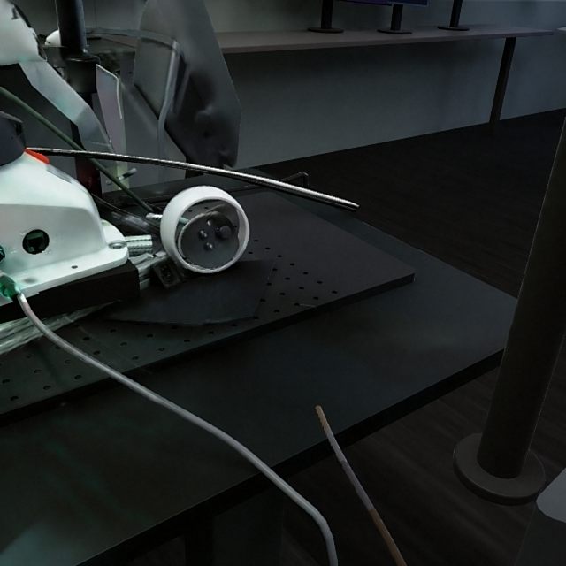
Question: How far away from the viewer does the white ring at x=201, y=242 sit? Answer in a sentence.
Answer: Its depth is about 64.3 cm.

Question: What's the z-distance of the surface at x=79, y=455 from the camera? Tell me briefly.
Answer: 43.6 cm, roughly.

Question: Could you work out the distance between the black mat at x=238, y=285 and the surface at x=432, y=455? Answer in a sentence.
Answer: I get 102.0 cm.

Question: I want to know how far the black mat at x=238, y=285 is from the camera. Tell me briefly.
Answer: Approximately 63.9 cm.

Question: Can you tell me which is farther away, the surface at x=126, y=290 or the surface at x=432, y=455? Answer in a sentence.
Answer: That would be the surface at x=432, y=455.

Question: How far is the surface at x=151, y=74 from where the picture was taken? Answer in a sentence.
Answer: The surface at x=151, y=74 sits about 144.7 cm away.

